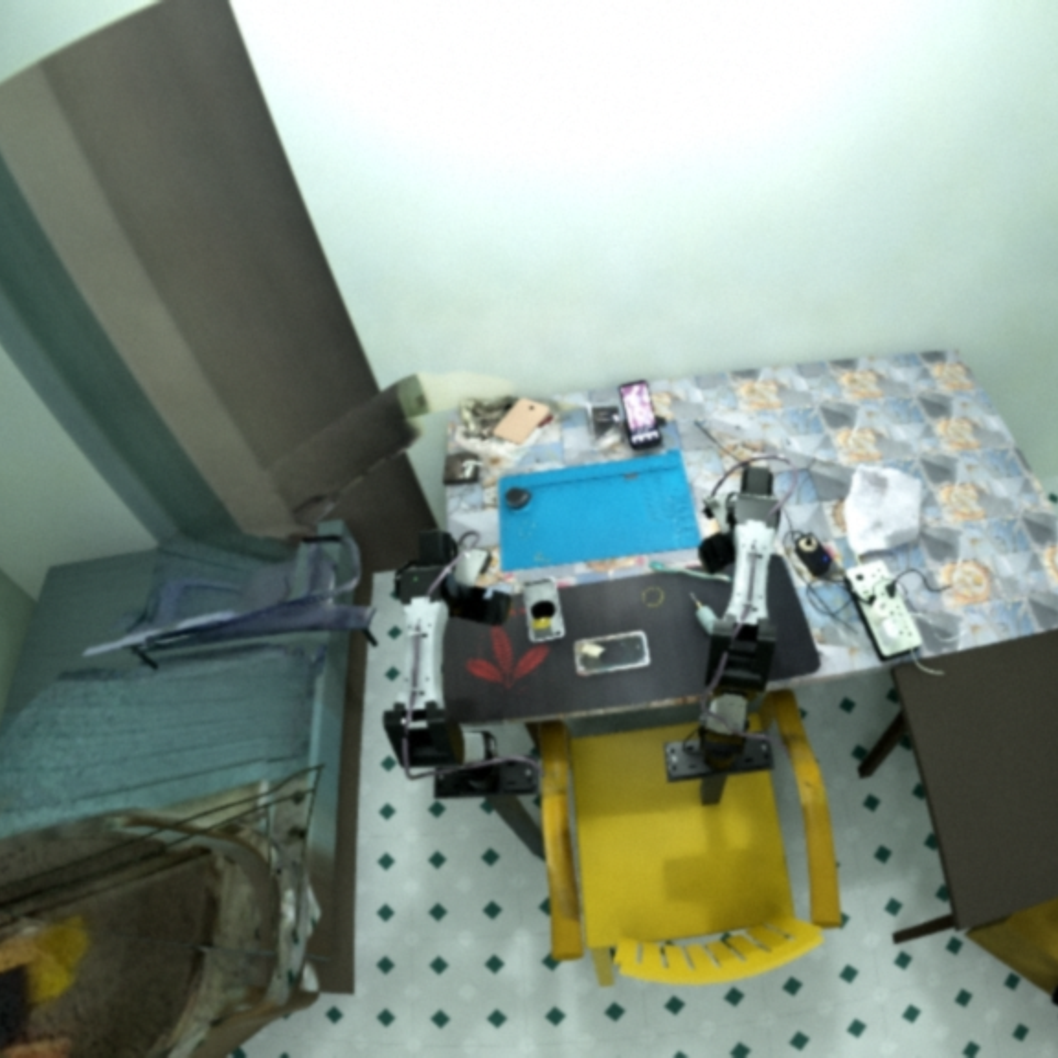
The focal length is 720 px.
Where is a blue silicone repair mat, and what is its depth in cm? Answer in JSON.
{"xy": [592, 529], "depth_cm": 169.3}
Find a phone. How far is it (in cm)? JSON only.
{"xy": [640, 408], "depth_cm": 176.6}
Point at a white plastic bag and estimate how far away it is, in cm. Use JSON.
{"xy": [889, 493], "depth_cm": 153.8}
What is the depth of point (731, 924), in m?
1.367
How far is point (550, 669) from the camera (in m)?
1.491
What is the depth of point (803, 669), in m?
1.392
